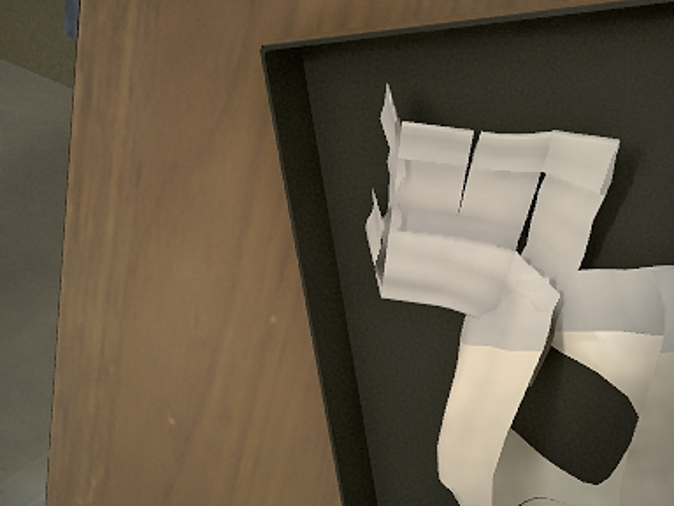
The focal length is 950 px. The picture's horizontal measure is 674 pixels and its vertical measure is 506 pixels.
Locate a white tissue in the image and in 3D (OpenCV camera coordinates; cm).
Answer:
(518, 315), at (4.6, 1.6, 24.0)

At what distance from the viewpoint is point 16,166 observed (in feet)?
4.039

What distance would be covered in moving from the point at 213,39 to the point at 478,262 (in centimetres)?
10.2

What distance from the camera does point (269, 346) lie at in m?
0.302

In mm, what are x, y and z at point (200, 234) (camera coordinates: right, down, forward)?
(-43, -6, 301)

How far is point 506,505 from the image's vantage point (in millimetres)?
254

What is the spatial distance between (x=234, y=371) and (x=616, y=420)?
12.6 centimetres

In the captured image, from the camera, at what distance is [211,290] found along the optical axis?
1.005ft

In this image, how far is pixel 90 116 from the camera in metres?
0.307

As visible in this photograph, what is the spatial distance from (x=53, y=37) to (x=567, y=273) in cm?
138.8

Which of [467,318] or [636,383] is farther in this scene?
[467,318]

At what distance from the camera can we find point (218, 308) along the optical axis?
30.7cm

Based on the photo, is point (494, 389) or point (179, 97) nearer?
point (494, 389)

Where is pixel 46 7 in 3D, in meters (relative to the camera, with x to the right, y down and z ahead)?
(-0.446, -0.376, 1.470)

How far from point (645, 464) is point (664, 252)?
58 millimetres

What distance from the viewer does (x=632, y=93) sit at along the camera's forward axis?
220mm

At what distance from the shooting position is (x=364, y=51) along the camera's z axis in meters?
0.250

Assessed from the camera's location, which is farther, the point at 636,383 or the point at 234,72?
the point at 234,72
